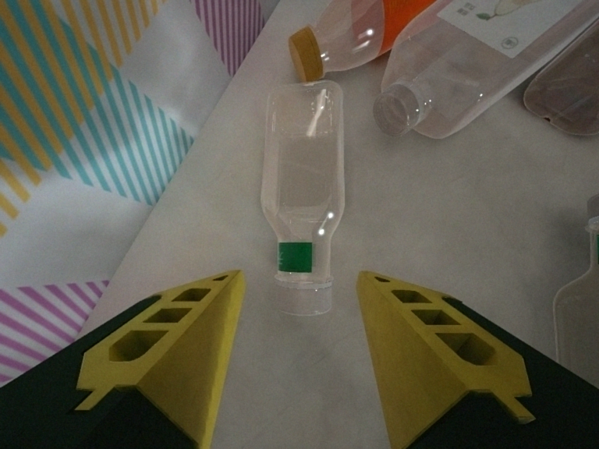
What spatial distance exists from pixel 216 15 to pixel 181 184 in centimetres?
16.8

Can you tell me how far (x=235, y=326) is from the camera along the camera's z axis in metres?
0.09

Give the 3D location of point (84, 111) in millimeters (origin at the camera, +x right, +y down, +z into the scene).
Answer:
(-151, -79, 127)

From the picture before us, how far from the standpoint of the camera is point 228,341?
0.08 m

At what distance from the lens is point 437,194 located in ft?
0.51

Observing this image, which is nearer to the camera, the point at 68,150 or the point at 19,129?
the point at 19,129

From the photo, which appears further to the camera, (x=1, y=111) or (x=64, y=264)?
(x=64, y=264)

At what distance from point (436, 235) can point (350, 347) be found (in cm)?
11.3

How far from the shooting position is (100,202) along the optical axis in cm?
15.5

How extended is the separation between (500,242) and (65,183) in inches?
13.05

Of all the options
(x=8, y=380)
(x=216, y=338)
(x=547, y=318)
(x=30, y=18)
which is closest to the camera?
(x=216, y=338)

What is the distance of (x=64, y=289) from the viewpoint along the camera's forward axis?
6.23 inches

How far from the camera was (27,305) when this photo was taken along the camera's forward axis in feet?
0.47

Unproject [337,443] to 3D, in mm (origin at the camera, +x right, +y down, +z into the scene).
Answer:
(28, 159, 131)

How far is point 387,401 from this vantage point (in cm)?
6.6

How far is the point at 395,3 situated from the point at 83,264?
343 mm

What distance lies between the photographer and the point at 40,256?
137 millimetres
